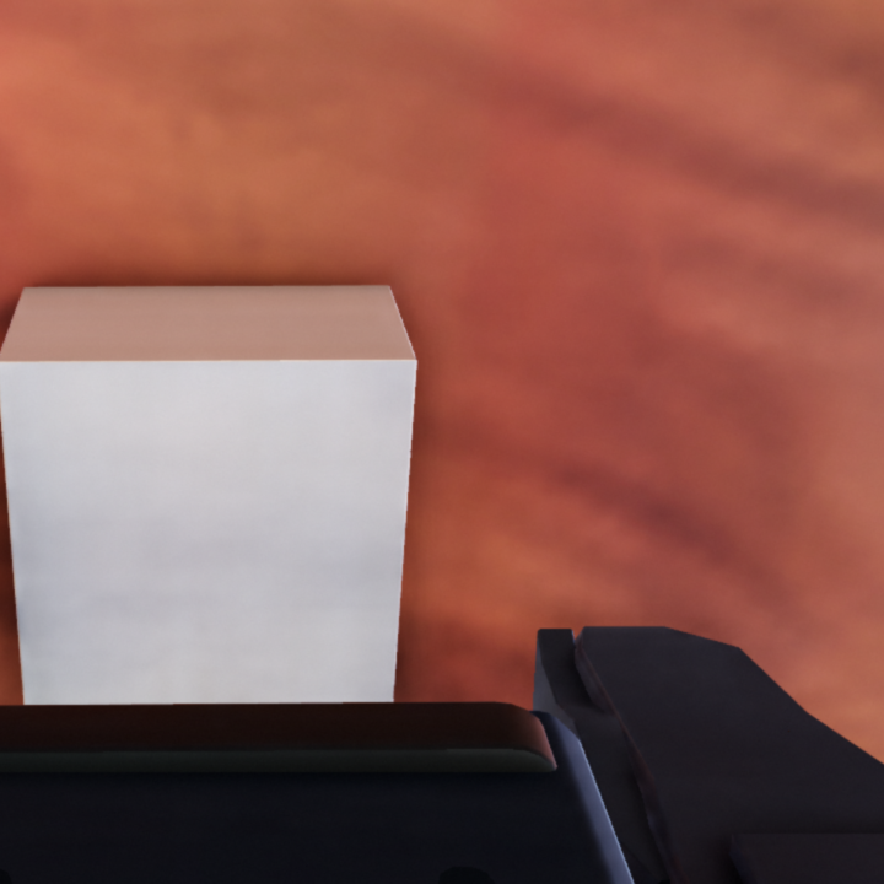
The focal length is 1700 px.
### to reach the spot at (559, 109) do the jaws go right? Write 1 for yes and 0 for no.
1

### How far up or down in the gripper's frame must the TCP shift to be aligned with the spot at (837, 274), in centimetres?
up 3.1 centimetres

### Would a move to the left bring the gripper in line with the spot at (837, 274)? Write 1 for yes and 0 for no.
0

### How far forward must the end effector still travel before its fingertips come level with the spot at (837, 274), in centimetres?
1.5 centimetres

